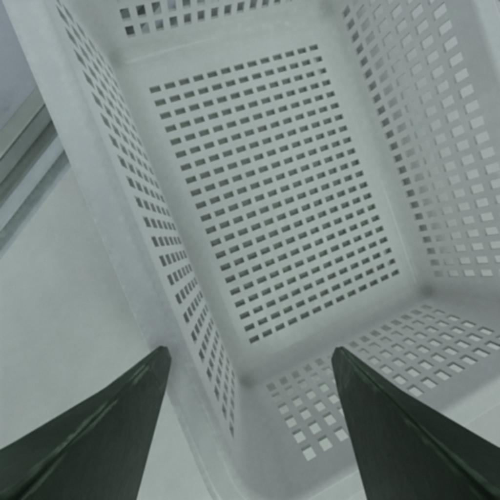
Query: Could you tell me how far to the left or right the white plastic basket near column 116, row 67 is from the fingers?
1) right: 10.5 centimeters
2) left: 10.5 centimeters
Result: 2) left: 10.5 centimeters
Query: Euclidean distance, fingertips → pixel column 470, row 161?
1) 61.0 centimeters
2) 33.3 centimeters
Result: 2) 33.3 centimeters
Query: How far in the gripper's pointing direction does the white plastic basket lie beyond the fingertips?
1) 20.9 centimeters
2) 10.7 centimeters
Result: 1) 20.9 centimeters
Query: Does the extended centerline of the gripper come within 3 centimeters of pixel column 230, row 49?
1) No
2) Yes
Result: 1) No
Query: would 17 centimeters of forward travel leave the gripper short of pixel column 315, row 103
1) No
2) Yes
Result: 2) Yes
